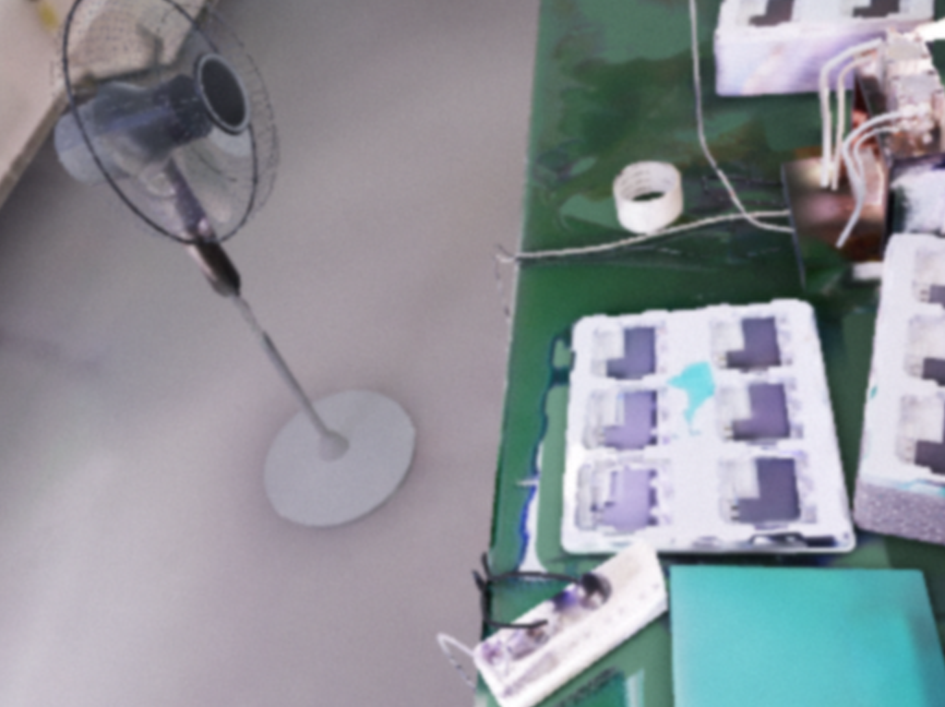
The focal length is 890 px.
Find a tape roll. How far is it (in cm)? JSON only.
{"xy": [647, 212], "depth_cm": 119.8}
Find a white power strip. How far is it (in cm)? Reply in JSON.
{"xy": [503, 655], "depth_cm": 84.3}
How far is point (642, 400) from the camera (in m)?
1.034
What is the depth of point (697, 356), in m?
1.044
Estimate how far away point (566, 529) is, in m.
0.947
